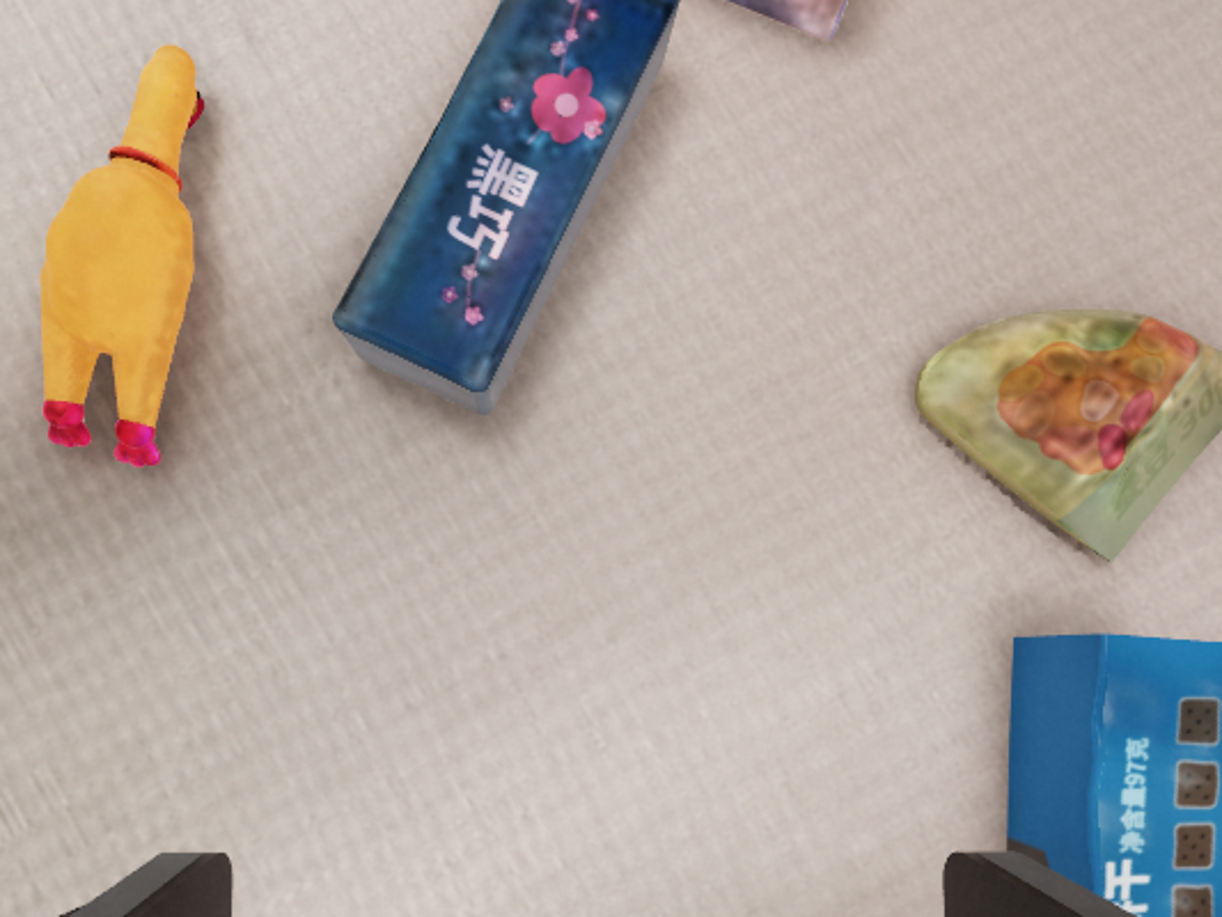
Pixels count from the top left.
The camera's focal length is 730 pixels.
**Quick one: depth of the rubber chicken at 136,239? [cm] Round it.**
~24 cm

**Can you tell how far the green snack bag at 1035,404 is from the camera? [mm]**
~260 mm

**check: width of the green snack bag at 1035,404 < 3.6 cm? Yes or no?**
no

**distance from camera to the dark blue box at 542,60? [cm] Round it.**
~24 cm

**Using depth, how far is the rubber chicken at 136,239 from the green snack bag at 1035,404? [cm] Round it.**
~32 cm

